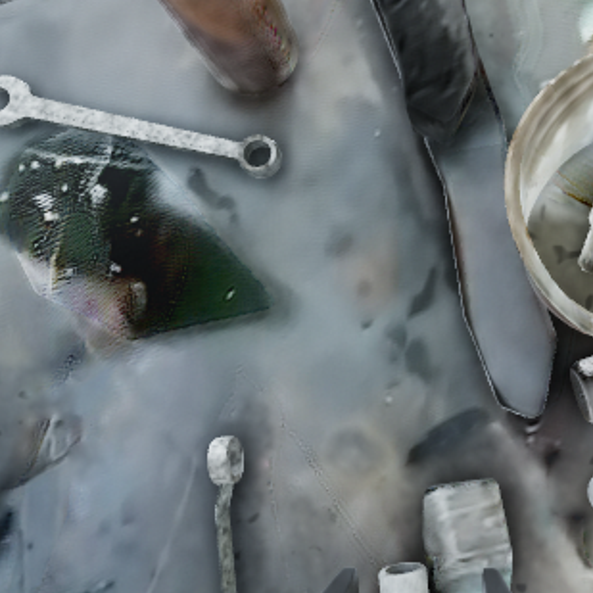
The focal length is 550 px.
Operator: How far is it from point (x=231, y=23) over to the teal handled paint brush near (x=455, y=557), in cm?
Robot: 24.5 cm
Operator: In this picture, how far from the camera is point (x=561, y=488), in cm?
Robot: 22.1 cm
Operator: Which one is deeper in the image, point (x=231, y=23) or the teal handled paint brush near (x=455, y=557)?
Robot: point (x=231, y=23)
